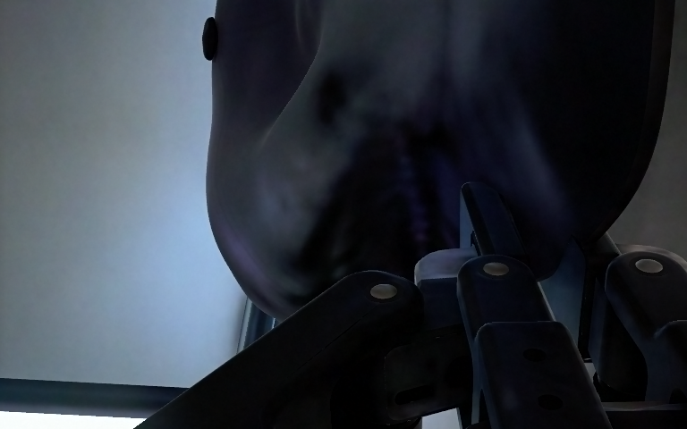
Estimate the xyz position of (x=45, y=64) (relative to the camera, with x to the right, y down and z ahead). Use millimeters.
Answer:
(-152, -76, 403)

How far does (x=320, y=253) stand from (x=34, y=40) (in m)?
0.273

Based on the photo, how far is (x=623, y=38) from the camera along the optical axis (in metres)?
0.108

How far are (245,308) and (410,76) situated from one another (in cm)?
31.4

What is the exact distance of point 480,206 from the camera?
0.498 ft

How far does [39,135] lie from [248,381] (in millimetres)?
346

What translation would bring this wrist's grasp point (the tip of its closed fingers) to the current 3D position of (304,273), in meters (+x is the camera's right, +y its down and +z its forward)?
(-0.047, 0.012, 0.029)

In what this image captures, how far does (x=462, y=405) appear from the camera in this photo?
0.126 meters

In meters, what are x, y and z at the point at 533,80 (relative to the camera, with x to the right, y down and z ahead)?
(0.032, -0.023, 0.134)

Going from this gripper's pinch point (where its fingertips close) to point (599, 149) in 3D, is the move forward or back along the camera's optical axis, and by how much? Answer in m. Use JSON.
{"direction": "back", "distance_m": 0.049}

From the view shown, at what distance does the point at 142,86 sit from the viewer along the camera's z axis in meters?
0.421

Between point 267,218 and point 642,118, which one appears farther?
point 267,218

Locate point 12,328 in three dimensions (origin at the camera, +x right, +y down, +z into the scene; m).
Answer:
(-0.176, 0.061, 0.419)

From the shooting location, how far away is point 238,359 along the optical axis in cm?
10.4

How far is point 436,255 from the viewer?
5.55 inches

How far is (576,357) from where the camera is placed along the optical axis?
0.094 m

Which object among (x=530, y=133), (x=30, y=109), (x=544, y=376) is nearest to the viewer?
(x=544, y=376)

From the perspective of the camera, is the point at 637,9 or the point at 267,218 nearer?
the point at 637,9

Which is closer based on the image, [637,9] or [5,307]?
[637,9]

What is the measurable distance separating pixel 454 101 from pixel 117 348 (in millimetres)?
328

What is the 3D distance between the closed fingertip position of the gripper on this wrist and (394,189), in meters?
0.032

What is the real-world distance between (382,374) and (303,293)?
0.089m

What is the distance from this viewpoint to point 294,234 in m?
0.190

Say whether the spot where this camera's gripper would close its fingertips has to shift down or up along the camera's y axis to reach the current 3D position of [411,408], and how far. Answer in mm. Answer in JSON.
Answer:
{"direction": "down", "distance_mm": 28}

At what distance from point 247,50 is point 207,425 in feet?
0.576

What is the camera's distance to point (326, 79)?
0.559ft

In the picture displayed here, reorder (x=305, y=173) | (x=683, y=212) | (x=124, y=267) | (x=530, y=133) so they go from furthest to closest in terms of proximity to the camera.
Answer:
(x=124, y=267), (x=683, y=212), (x=305, y=173), (x=530, y=133)
